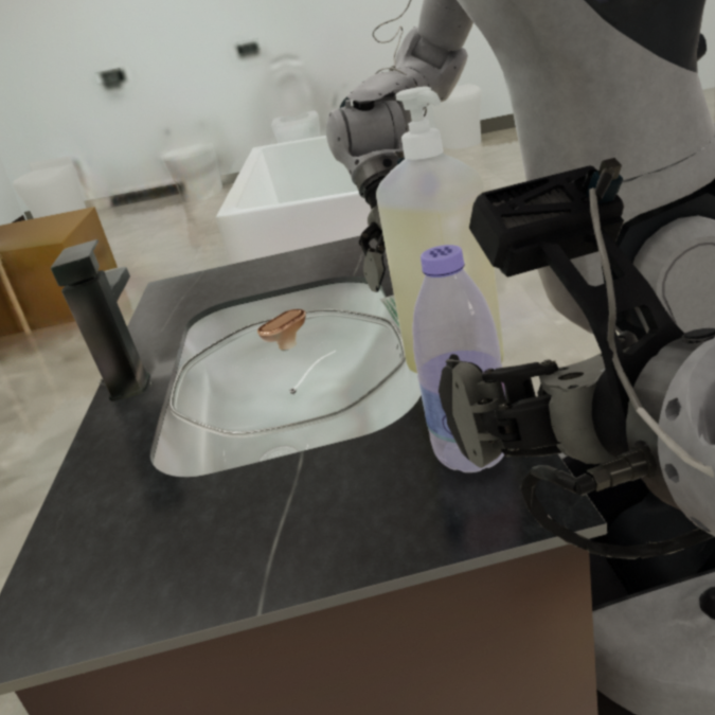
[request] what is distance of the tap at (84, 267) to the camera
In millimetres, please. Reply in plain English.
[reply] About 728 mm from the camera.
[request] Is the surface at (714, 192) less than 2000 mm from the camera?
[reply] yes
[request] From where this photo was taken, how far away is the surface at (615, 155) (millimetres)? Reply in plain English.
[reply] It's 655 mm away.
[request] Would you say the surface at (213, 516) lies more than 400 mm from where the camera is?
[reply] yes
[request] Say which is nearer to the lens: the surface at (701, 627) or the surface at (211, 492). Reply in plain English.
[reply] I'd say the surface at (211, 492).
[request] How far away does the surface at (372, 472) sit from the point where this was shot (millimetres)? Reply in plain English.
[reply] I'd say 589 mm.
